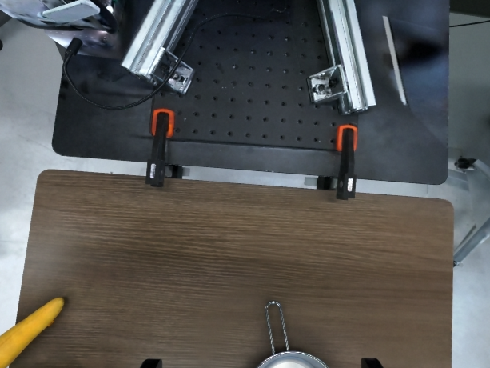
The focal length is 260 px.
(1) Vertically, in the gripper's view, how far is the surface at column 290, row 4 from the jaws' center line?
(a) down 0.33 meters
(b) up 0.33 meters
Solution: b
(2) Is the surface at column 224, row 100 on the gripper's right or left side?
(a) right
(b) left
Solution: b
(3) how far in front of the tool tip is the surface at column 290, row 4, along the approach
(a) 0.04 meters
(b) 0.14 meters
(c) 0.27 meters
(d) 0.07 meters
Solution: c
(4) How should the TCP move, along its own three axes, to reach the surface at column 61, row 146?
(a) left 0.28 meters; up 0.11 meters; forward 0.25 meters
(b) right 0.28 meters; up 0.11 meters; forward 0.25 meters
(c) right 0.28 meters; down 0.11 meters; forward 0.25 meters
(d) left 0.28 meters; down 0.11 meters; forward 0.25 meters
Solution: a
(5) In the direction the gripper is pointing, how far off is the surface at column 224, row 100?
(a) 0.26 meters
(b) 0.41 meters
(c) 0.10 meters
(d) 0.16 meters
Solution: a
(6) how much do we shift the wrist sideways to center the fingers on the surface at column 290, row 4
(a) right 0.05 meters
(b) left 0.05 meters
Solution: a
